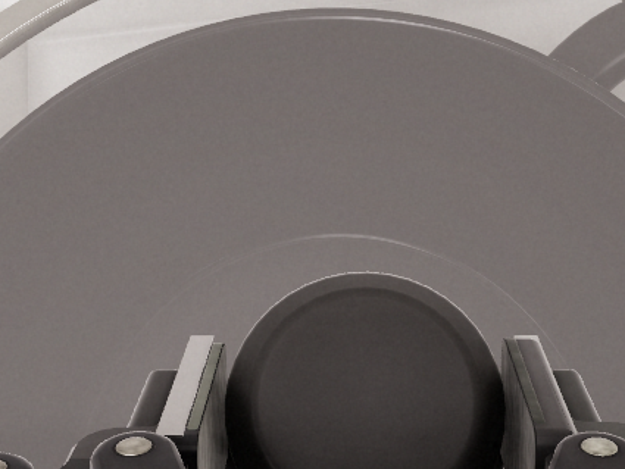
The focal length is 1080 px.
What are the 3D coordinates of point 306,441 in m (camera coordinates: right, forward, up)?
(-0.001, 0.169, -0.032)

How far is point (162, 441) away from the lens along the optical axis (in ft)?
0.495

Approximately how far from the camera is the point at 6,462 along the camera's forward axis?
146 millimetres

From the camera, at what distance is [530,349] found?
0.183 m

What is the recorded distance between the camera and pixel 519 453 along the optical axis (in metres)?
0.171

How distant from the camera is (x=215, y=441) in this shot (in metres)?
0.178

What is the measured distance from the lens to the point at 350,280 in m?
0.181

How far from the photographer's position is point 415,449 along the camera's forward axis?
0.550 ft

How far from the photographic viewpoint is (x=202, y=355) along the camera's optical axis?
0.184 m

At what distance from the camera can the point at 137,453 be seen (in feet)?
0.484

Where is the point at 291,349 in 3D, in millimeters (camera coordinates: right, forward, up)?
(-3, 174, -18)
